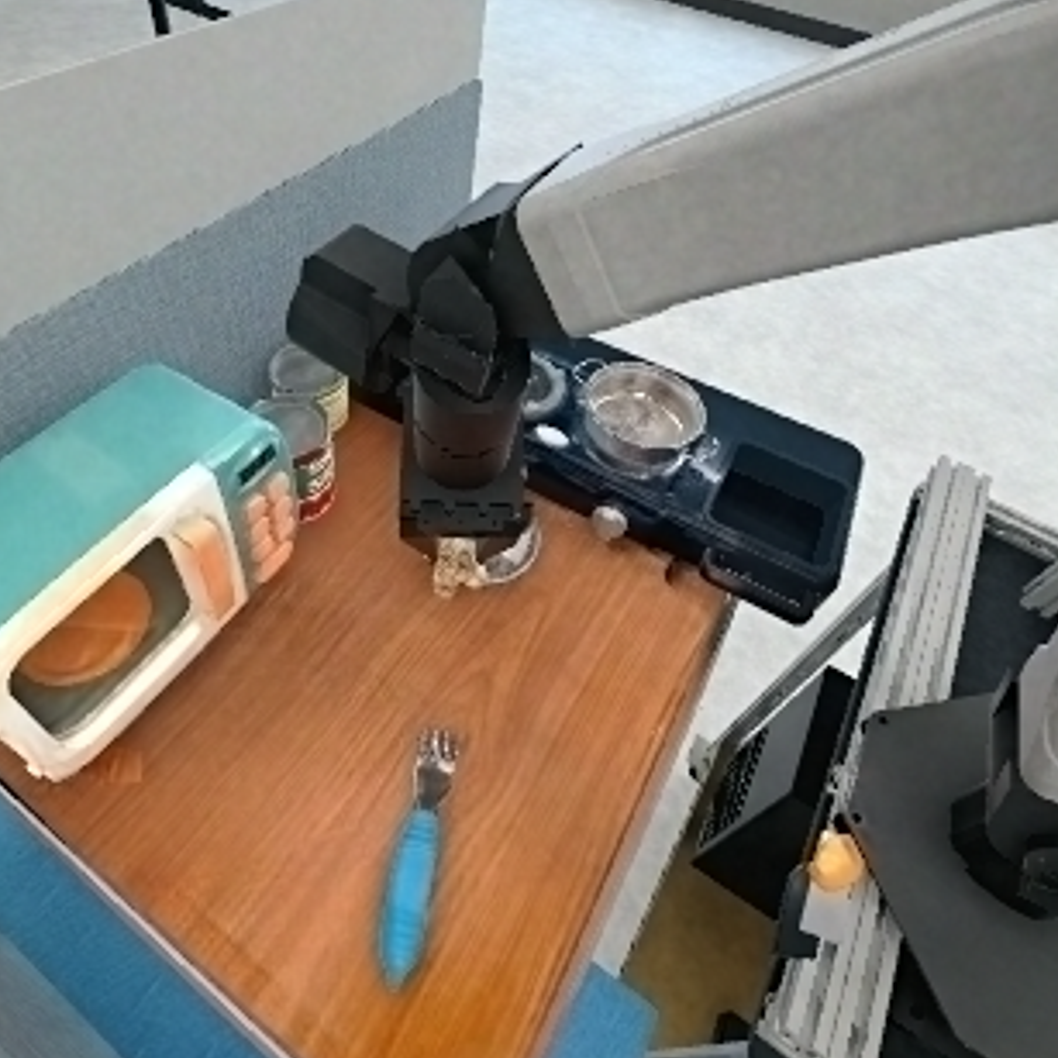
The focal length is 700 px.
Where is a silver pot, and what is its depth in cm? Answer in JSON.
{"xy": [663, 408], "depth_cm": 60.6}
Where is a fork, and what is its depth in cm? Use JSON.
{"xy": [429, 797], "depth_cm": 42.3}
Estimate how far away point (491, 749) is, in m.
0.451
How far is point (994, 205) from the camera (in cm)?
17.7
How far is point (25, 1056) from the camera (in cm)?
37.8
